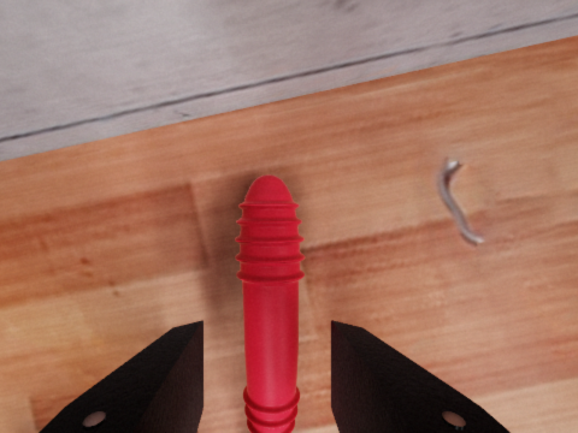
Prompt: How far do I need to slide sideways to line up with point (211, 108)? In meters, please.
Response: 0.019 m to the left

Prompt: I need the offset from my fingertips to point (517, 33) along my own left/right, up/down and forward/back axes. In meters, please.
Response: 0.079 m to the right, 0.100 m up and 0.007 m forward

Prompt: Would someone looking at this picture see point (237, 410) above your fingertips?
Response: no

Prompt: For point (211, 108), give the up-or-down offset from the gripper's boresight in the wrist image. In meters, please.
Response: 0.079 m up

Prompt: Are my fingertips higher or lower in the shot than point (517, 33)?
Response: lower

